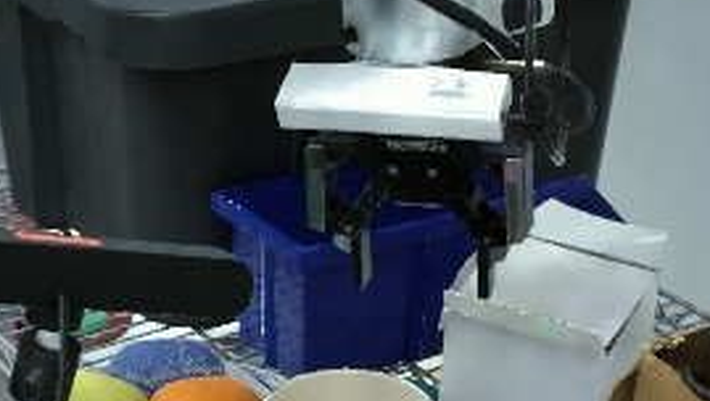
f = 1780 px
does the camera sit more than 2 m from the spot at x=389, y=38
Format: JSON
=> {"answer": false}
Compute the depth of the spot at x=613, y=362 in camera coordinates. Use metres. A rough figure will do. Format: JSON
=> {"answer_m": 1.2}
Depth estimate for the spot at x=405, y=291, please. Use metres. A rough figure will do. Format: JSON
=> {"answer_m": 1.4}
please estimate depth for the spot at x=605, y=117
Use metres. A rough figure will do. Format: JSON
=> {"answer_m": 1.7}
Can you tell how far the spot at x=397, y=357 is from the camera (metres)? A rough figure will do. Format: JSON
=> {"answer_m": 1.4}
